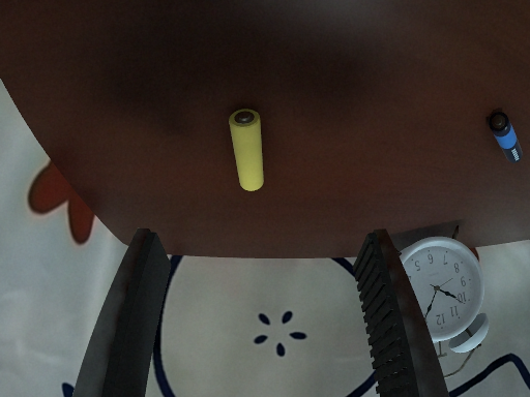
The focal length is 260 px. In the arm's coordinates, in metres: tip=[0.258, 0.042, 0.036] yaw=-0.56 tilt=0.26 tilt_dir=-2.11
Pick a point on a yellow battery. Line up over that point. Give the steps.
Yellow battery: pixel (241, 125)
Spot straight below the gripper: (261, 125)
Offset right in the picture ≈ -0.008 m
Offset up in the picture ≈ 0.011 m
Picture right, in the arm's axes = (cos(yaw), sin(yaw)) = (cos(-0.56), sin(-0.56)) = (0.847, -0.531)
Picture up, in the arm's axes = (-sin(yaw), cos(yaw)) = (0.531, 0.847)
Move = offset right × picture right + offset up × picture up = -0.008 × (0.847, -0.531) + 0.011 × (0.531, 0.847) = (-0.001, 0.014) m
Goal = tip + move = (0.258, 0.042) + (-0.001, 0.014) = (0.257, 0.056) m
Distance to move = √((-0.001)² + 0.014²) = 0.014 m
Lined up before the move (within 0.02 m)? 0.014 < 0.02, so yes
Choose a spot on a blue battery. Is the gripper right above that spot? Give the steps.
Blue battery: pixel (510, 149)
Spot straight below the gripper: (261, 125)
Offset right in the picture ≈ 0.156 m
Offset up in the picture ≈ 0.009 m (as if seen from straight overhead; perspective puts the point's pixel below the landing spot)
Picture right, in the arm's axes = (cos(yaw), sin(yaw)) = (cos(-0.56), sin(-0.56)) = (0.847, -0.531)
Picture up, in the arm's axes = (-sin(yaw), cos(yaw)) = (0.531, 0.847)
Move = offset right × picture right + offset up × picture up = 0.156 × (0.847, -0.531) + 0.009 × (0.531, 0.847) = (0.137, -0.075) m
Goal = tip + move = (0.258, 0.042) + (0.137, -0.075) = (0.395, -0.033) m
Distance to move = √(0.137² + (-0.075)²) = 0.156 m
Lined up (within 0.02 m)? 0.156 ≥ 0.02, so no
